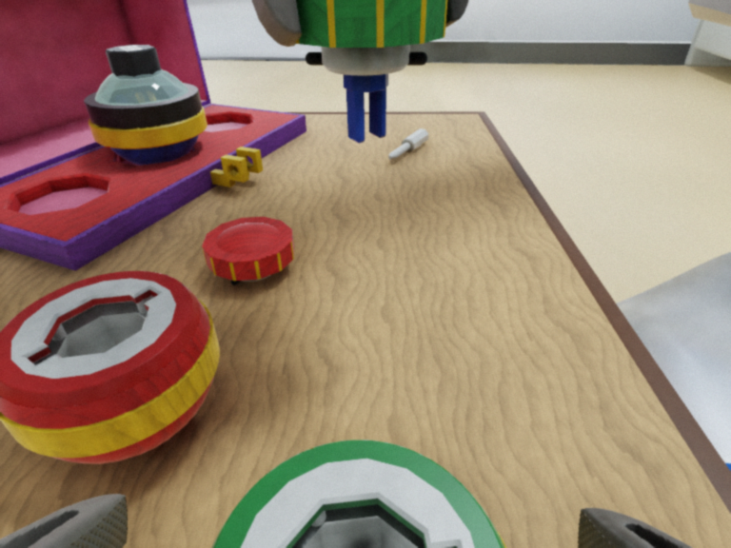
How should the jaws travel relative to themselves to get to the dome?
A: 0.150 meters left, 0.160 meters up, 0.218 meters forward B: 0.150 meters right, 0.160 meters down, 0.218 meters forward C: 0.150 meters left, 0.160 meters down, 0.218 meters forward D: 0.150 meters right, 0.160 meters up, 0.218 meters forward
A: 0.150 meters left, 0.160 meters up, 0.218 meters forward
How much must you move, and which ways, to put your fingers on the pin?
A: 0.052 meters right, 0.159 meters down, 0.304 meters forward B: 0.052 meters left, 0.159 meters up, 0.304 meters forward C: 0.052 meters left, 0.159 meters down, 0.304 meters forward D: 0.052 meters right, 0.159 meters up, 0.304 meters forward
D: 0.052 meters right, 0.159 meters up, 0.304 meters forward
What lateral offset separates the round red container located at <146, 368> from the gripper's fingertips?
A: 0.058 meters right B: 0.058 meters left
B: 0.058 meters left
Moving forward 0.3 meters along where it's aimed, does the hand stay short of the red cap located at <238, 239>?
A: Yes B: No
B: No
